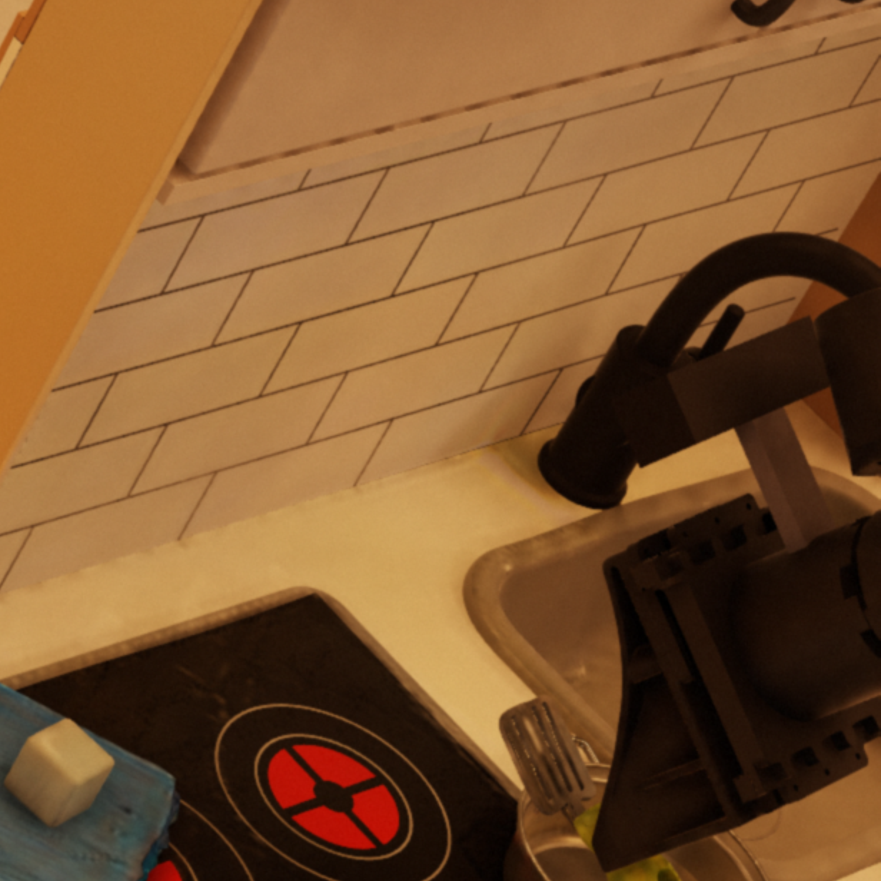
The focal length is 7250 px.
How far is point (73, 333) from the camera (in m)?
2.31
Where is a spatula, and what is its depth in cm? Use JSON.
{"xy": [554, 794], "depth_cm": 250.4}
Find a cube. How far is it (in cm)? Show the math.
Pixel: (65, 750)
Edges: (27, 807), (90, 738)
Span in the image = sqrt((90 - 27)^2 + (807 - 738)^2) = 93 px
Real span ≈ 3.2 cm
Distance from the camera = focal length * real span / span in the image = 7250 * 3.2 / 93 = 249.5 cm
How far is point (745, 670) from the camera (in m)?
2.42
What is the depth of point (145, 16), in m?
2.26
